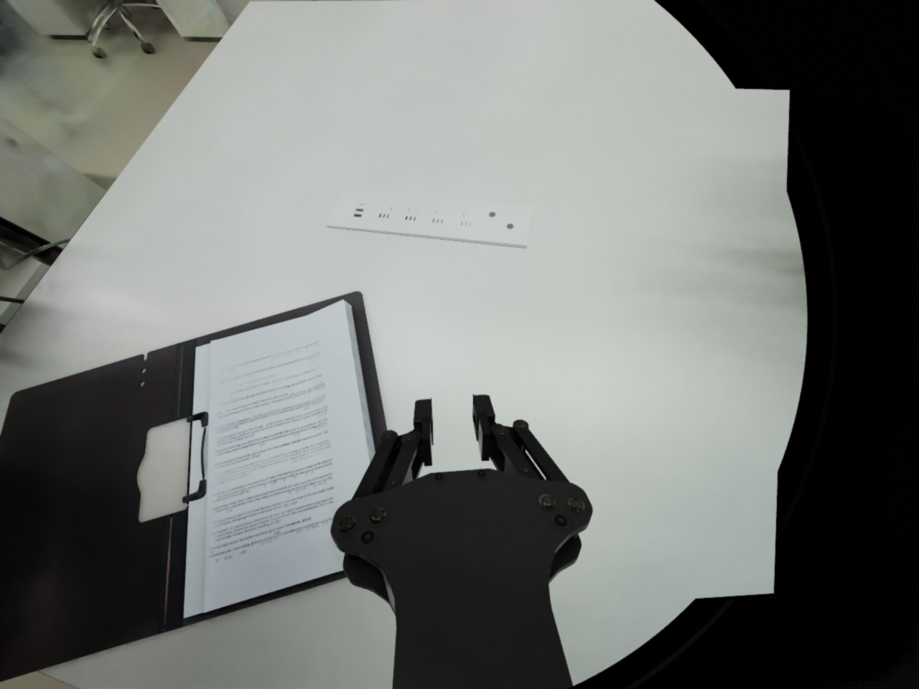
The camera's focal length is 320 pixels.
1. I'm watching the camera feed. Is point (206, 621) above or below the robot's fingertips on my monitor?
below
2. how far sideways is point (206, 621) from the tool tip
24.8 cm left
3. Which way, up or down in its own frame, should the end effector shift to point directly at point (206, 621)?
down
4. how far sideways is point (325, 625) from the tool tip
12.5 cm left
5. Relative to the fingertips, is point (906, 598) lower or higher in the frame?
lower
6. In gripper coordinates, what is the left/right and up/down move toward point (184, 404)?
32.8 cm left / 15.1 cm down
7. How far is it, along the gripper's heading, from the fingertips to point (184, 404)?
20.7 cm
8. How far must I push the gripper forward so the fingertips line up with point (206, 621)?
2.5 cm
